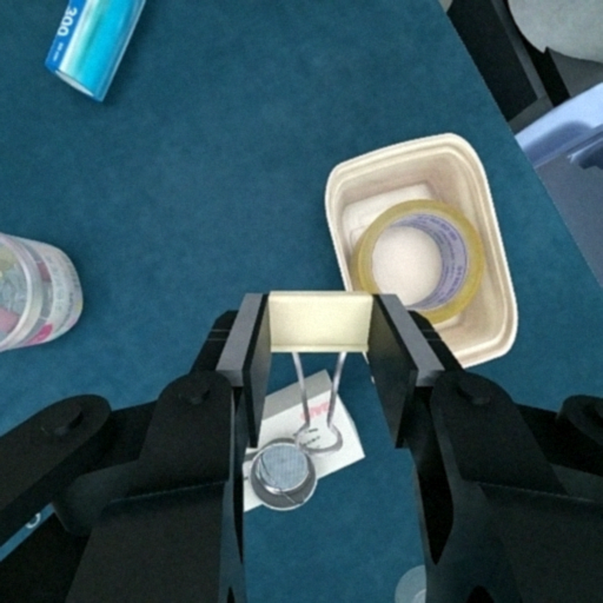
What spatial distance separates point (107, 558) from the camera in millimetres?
27

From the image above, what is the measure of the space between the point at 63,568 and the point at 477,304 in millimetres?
310

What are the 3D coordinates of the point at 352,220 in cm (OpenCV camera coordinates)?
(4.9, -7.7, 29.8)

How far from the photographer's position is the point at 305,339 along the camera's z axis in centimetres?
9.6

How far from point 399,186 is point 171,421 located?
0.955 ft

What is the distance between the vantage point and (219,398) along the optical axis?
0.168 ft

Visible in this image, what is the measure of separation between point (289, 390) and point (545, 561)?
0.890ft

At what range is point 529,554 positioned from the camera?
28mm

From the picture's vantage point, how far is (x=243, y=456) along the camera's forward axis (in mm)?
61

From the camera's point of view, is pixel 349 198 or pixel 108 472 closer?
pixel 108 472

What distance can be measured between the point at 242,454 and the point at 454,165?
281mm

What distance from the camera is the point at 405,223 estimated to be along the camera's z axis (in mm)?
278

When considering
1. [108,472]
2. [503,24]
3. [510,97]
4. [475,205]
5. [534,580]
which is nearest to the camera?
[534,580]

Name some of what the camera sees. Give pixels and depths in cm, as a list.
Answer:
- cream binder clip (346,325): 9.4 cm
- clear plastic round container (59,272): 26.9 cm
- small steel strainer (292,476): 24.3 cm
- blue cylinder (93,38): 25.1 cm

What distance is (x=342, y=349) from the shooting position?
3.77 inches

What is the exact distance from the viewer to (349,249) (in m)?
0.299

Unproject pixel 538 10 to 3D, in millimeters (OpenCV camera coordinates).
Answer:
(202, -249, 265)

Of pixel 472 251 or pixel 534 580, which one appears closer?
pixel 534 580
